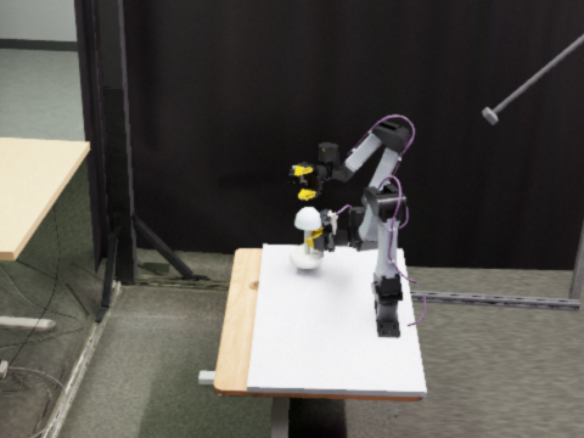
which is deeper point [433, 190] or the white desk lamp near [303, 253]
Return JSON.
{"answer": "point [433, 190]"}
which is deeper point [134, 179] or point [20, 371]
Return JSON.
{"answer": "point [134, 179]"}
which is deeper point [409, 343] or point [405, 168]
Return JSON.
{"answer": "point [405, 168]"}
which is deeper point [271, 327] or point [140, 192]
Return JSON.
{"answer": "point [140, 192]"}
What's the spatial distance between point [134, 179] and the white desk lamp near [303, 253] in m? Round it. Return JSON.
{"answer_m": 1.4}
